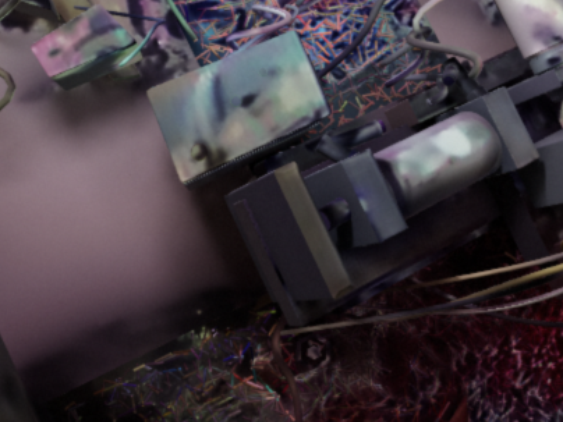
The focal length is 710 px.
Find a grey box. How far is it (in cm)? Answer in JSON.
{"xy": [238, 106], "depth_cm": 47.4}
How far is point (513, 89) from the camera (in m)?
0.496
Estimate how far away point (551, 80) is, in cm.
46.5
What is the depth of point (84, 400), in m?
0.632
